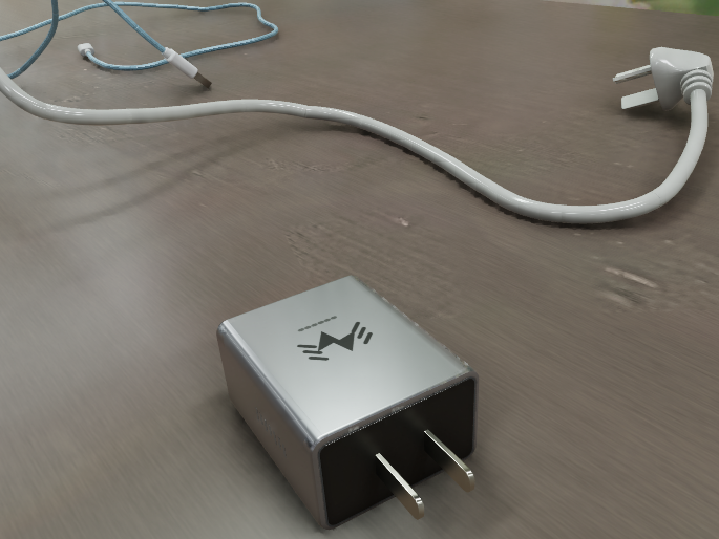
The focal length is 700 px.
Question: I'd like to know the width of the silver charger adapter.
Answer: around 0.053 m

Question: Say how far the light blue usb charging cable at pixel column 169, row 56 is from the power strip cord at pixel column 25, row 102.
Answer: around 0.166 m

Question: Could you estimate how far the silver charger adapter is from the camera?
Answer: around 0.159 m

